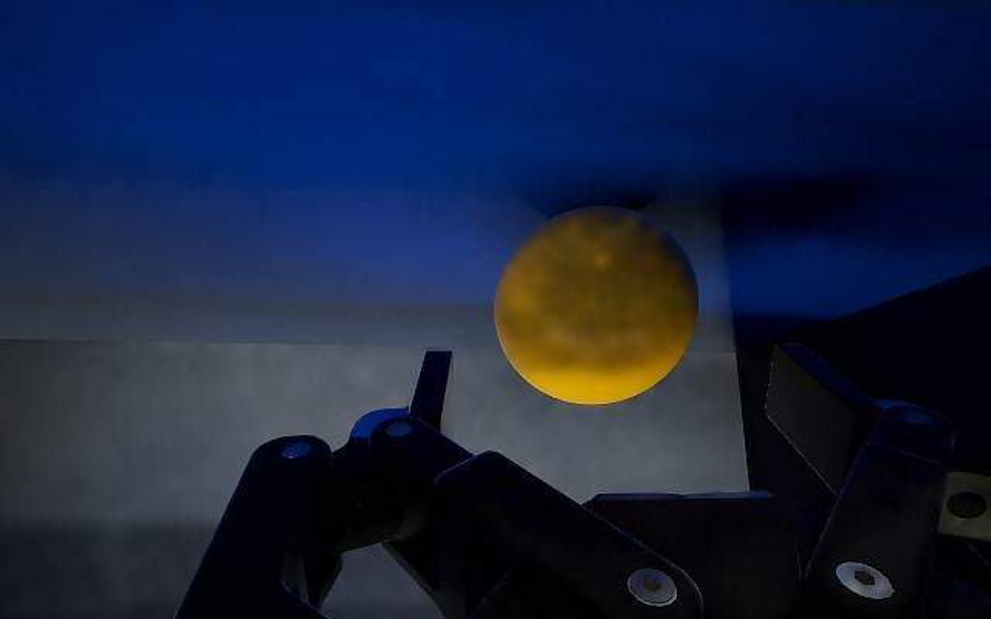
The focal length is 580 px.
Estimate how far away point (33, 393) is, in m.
0.38
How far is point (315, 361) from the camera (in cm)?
40.2
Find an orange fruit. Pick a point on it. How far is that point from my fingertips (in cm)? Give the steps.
Where the fingertips would meet: pixel (601, 359), depth ≈ 17.0 cm
Orange fruit: pixel (630, 304), depth ≈ 15.1 cm
Forward = object depth − fingertip depth = 15.1 − 17.0 = -1.9 cm
Right of the fingertips ≈ 0.4 cm
Down from the fingertips ≈ -1.6 cm
Total distance = √(forward² + right² + down²) = √((-1.9)² + 0.4² + (-1.6)²) = 2.5 cm
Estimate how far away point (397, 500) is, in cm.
10.9
